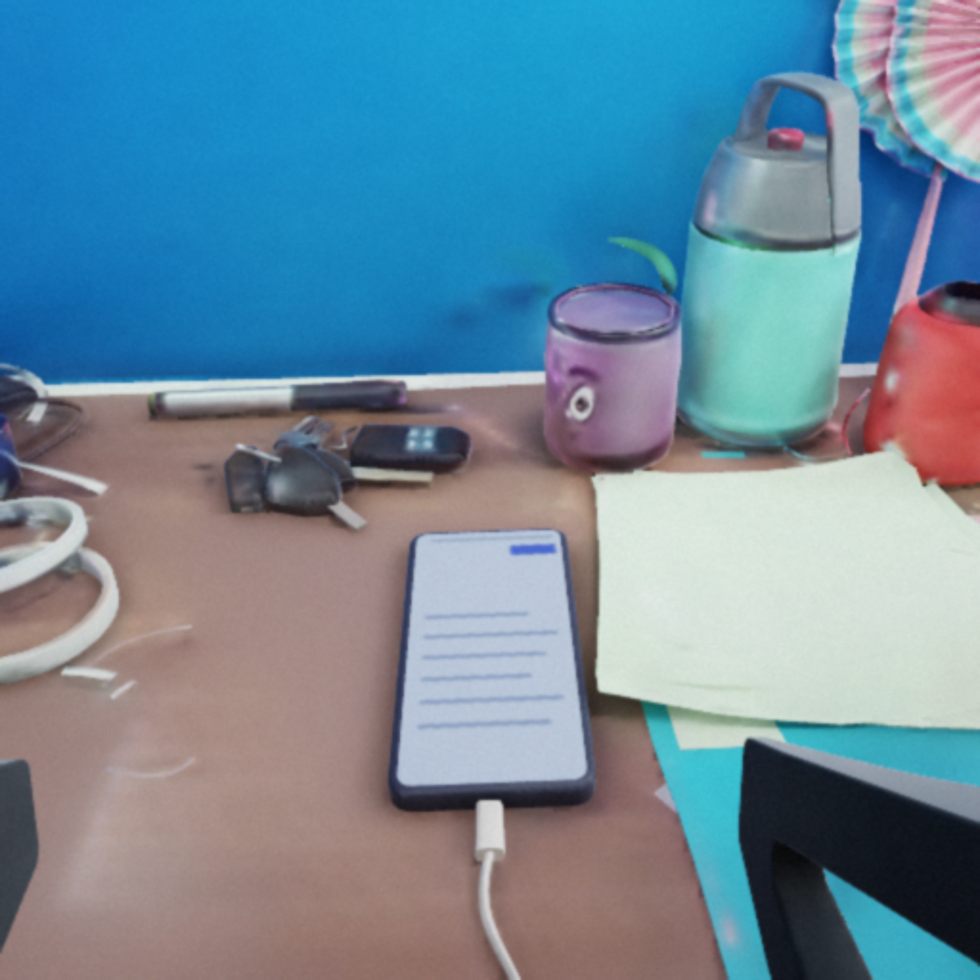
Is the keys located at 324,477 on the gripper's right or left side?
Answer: left
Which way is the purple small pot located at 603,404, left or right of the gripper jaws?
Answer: right
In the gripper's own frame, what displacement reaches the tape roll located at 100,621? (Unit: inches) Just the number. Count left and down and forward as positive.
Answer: (+6, +4, +12)
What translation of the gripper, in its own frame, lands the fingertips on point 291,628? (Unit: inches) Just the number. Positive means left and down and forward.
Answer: (+3, +4, +13)
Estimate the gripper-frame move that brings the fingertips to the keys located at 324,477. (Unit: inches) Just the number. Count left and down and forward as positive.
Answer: (+3, +2, +16)
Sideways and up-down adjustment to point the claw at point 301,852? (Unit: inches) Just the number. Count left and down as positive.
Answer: (+2, +6)
